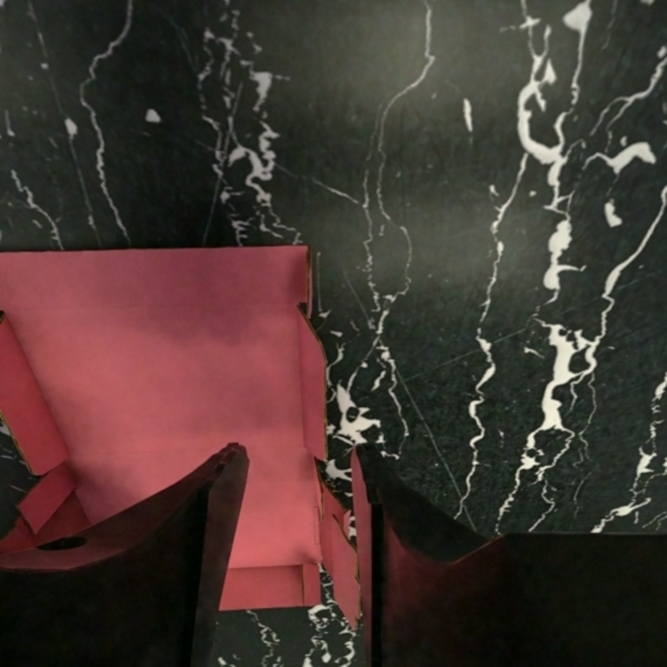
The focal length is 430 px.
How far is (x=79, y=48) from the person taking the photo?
0.426 ft

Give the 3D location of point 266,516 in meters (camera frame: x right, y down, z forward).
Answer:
(-0.038, 0.102, 0.243)

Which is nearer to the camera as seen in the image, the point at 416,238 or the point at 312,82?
the point at 312,82

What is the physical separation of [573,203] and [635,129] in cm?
2.9

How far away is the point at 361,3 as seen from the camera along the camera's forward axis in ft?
0.418

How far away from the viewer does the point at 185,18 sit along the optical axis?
0.127 meters

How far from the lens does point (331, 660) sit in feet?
1.120

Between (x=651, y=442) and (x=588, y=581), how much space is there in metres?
0.252

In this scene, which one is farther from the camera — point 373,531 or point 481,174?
point 481,174

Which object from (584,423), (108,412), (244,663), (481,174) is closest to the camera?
(481,174)

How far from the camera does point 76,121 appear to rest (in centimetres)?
14.0

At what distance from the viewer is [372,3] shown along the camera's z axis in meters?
0.128

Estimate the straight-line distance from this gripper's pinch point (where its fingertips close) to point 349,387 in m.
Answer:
0.065

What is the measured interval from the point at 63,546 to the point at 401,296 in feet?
0.452

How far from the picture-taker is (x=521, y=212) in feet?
0.532

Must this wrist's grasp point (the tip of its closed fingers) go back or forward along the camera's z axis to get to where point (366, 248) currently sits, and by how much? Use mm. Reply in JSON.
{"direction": "forward", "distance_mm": 28}

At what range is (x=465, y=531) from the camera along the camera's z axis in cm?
7.8

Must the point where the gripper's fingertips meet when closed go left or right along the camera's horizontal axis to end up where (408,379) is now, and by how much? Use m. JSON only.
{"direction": "right", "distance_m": 0.045}

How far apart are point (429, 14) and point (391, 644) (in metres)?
0.163

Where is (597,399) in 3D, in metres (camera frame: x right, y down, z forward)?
(0.129, 0.032, 0.213)

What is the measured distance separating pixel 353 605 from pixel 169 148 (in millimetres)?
225

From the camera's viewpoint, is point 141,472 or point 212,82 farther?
point 141,472

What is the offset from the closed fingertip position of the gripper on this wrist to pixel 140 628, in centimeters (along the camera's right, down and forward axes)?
(-2.2, 1.7, -6.5)

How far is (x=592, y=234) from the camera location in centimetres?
16.8

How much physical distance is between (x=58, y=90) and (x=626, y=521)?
1.150 ft

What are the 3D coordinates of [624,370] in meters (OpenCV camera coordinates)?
(0.137, 0.017, 0.204)

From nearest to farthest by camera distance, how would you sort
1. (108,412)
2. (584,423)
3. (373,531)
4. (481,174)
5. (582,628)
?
(582,628)
(373,531)
(481,174)
(108,412)
(584,423)
